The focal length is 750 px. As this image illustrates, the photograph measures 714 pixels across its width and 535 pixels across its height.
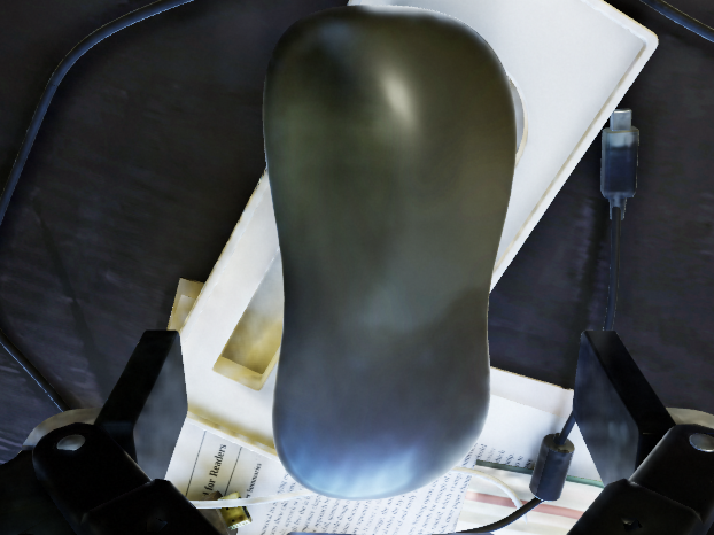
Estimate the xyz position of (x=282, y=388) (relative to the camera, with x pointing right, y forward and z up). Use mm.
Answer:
(-24, 248, -40)

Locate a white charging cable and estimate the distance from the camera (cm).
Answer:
(248,502), 31.1 cm

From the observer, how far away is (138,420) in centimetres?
13.0

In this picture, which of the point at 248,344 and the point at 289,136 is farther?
the point at 248,344

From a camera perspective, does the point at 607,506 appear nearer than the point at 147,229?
Yes

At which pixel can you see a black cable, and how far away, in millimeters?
(157, 5), 236 millimeters

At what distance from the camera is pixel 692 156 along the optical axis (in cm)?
27.2

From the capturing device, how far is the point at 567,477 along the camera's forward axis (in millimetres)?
321

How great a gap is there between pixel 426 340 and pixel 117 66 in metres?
0.14

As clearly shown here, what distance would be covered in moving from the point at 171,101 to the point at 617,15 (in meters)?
0.15

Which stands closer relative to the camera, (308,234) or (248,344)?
(308,234)

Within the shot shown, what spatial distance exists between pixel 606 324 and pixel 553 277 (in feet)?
0.09

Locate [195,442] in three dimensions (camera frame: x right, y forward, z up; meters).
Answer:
(-0.068, 0.319, -0.074)

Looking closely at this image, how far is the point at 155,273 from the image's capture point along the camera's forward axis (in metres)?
0.29

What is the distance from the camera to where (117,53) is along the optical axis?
0.26 metres

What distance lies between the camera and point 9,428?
32.1 centimetres

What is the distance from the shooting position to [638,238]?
11.21 inches

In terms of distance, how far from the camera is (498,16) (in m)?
0.24

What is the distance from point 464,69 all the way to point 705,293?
0.15 metres
